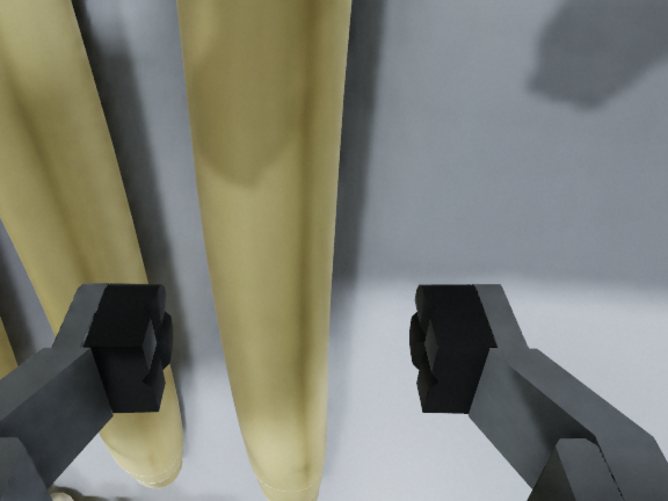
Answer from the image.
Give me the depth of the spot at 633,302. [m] 0.155 m
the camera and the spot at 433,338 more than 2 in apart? yes
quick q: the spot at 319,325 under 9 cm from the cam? no
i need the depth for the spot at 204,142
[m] 0.113 m
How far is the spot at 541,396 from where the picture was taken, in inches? 3.3 in
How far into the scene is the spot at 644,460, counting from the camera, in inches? 3.0 in
